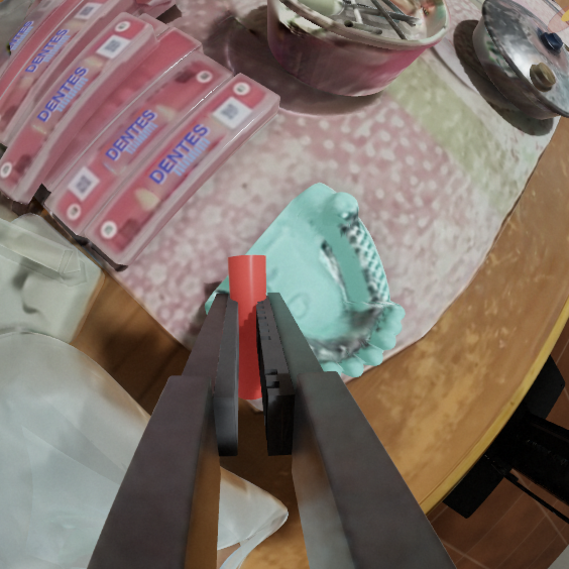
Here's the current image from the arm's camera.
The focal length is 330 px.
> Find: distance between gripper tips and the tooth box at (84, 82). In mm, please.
It's 111 millimetres.
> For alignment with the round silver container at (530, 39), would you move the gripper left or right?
Pretty sure it's right.
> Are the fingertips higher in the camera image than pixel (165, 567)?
Yes.
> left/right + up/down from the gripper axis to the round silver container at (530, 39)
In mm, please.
Move the gripper 154 millimetres to the right and 141 millimetres up.
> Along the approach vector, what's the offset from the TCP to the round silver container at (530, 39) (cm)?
2.9 centimetres along the approach axis.
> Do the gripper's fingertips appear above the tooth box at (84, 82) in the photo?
No.
